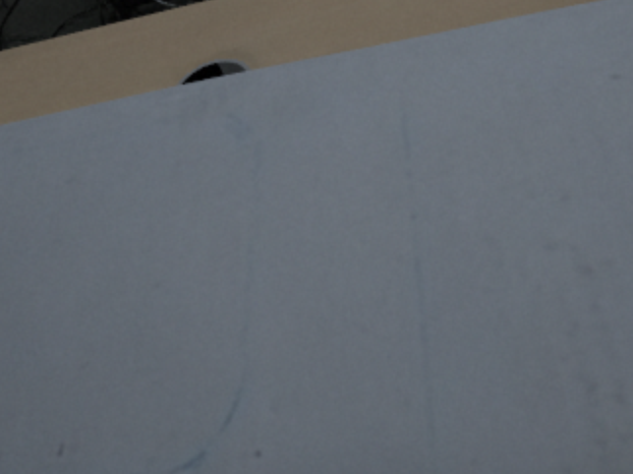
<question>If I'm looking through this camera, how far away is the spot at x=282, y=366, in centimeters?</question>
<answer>26.0 centimeters</answer>
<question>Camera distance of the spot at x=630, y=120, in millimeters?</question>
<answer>266 millimeters</answer>
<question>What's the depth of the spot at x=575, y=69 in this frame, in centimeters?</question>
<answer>28.8 centimeters</answer>
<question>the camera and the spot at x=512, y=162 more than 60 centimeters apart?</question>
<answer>nope</answer>
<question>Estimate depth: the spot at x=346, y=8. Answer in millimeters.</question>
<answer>384 millimeters</answer>
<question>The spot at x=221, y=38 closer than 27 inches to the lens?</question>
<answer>yep</answer>
